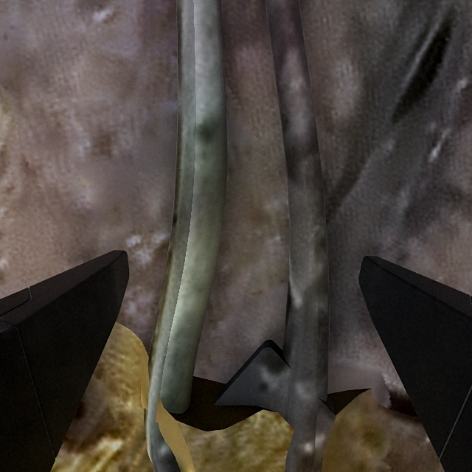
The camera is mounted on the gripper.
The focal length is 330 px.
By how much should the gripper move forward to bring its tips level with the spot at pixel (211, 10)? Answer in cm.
Roughly 2.3 cm
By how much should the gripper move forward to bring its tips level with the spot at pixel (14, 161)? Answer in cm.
Roughly 2.3 cm
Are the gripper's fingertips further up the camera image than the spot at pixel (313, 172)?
No
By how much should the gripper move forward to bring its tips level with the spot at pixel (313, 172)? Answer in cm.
Roughly 1.1 cm
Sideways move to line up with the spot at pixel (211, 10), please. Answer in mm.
Left: 11 mm
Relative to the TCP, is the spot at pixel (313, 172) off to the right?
Yes
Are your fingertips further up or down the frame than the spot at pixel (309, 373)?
Up
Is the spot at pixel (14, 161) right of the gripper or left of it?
Left
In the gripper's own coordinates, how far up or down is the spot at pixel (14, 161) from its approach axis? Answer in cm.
Up: 3.2 cm
